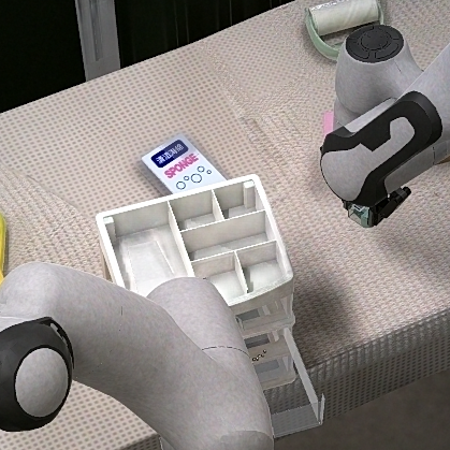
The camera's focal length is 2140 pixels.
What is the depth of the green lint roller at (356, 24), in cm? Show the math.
Physical size ≈ 11.4 cm
Opposite edges: (310, 37), (383, 17)
Size in the image = sqrt((383 - 310)^2 + (37 - 17)^2) = 76 px
Depth = focal length * physical size / size in the image = 2140 * 11.4 / 76 = 321.0 cm
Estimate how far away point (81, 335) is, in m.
2.158
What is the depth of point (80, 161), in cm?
301.4
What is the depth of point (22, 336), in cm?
205.1
